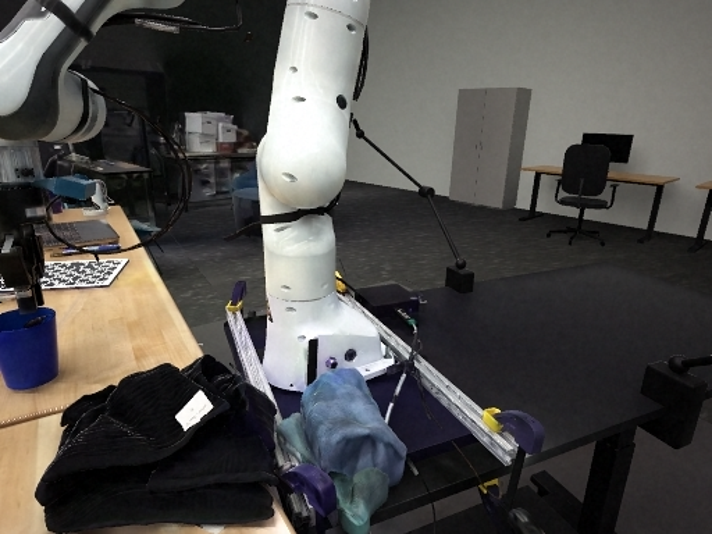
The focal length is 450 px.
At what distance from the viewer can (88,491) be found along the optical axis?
1.408 ft

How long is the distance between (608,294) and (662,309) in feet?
0.414

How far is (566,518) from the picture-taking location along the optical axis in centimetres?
143.9

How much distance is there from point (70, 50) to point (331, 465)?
54.2 cm

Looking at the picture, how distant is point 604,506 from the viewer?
1270 mm

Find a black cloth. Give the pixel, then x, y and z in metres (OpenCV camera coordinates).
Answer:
(157, 431), at (-0.216, 0.179, 0.489)

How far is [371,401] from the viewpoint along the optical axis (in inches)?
23.14

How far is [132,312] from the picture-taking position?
87.6 centimetres

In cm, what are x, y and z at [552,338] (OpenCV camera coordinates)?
(40.8, 14.9, 93.1)

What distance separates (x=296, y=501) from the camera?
0.470 metres

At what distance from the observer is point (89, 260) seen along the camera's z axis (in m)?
1.148

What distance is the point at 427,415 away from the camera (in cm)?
64.8

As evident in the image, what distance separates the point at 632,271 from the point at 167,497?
1.394 metres

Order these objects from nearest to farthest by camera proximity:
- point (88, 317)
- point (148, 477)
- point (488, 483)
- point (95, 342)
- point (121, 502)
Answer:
point (121, 502) → point (148, 477) → point (488, 483) → point (95, 342) → point (88, 317)

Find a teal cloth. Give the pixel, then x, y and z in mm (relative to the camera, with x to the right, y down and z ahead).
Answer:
(360, 474), at (6, 235, 508)

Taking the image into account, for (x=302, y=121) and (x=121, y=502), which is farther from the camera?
(x=302, y=121)

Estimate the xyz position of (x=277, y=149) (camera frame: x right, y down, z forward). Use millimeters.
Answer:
(-94, -141, 539)

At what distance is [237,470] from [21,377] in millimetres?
374
